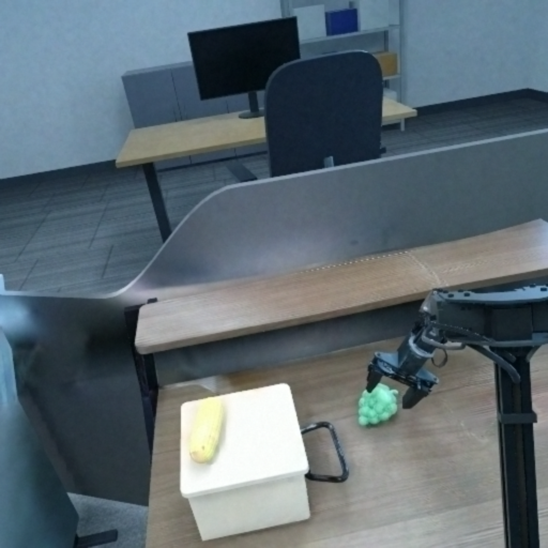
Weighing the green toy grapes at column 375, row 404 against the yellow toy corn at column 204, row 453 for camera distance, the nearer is the yellow toy corn.
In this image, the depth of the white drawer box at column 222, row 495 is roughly 58.0 centimeters.
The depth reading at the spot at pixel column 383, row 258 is 92.7 centimeters.
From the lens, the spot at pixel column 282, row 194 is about 88.7 centimeters away.
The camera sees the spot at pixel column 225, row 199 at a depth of 88.2 centimeters.
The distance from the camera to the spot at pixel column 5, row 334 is 121.9 centimeters.
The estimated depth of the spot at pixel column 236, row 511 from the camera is 59.7 centimeters.
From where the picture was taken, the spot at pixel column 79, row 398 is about 127.4 centimeters away.
